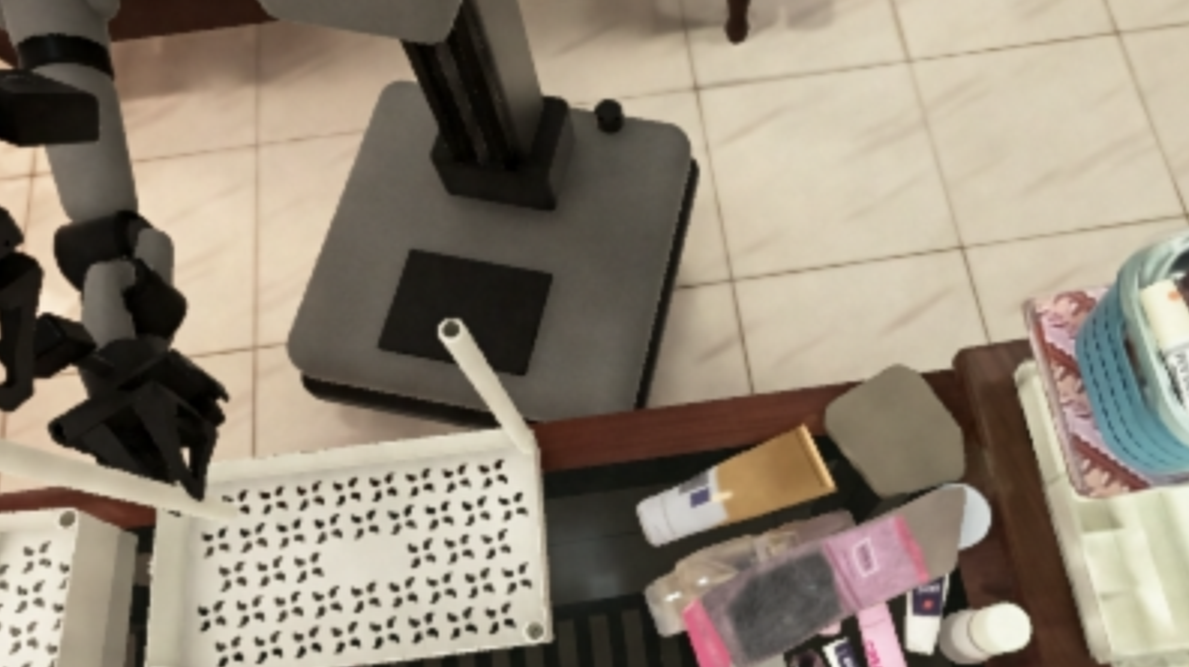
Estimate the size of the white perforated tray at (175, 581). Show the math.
Physical size ~ 33.2 cm
Opposite edges: (153, 580), (545, 534)
Apparent size = sqrt((545 - 153)**2 + (580 - 534)**2) = 395 px
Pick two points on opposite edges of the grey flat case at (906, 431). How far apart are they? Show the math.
Physical size ~ 10.3 cm
Opposite edges: (858, 468), (942, 404)
Apparent size = sqrt((942 - 858)**2 + (468 - 404)**2) = 106 px
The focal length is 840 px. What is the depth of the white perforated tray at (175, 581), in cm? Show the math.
Distance from the camera = focal length * physical size / apparent size = 840 * 33.2 / 395 = 70.6 cm
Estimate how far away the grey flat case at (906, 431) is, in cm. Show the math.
Distance from the camera = focal length * physical size / apparent size = 840 * 10.3 / 106 = 81.6 cm
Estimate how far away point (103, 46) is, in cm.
69.9
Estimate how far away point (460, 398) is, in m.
1.096
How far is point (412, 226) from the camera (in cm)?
114.5
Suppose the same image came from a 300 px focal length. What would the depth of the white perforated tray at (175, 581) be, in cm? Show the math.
Distance from the camera = focal length * physical size / apparent size = 300 * 33.2 / 395 = 25.2 cm
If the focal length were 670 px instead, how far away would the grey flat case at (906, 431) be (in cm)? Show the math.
Distance from the camera = focal length * physical size / apparent size = 670 * 10.3 / 106 = 65.1 cm
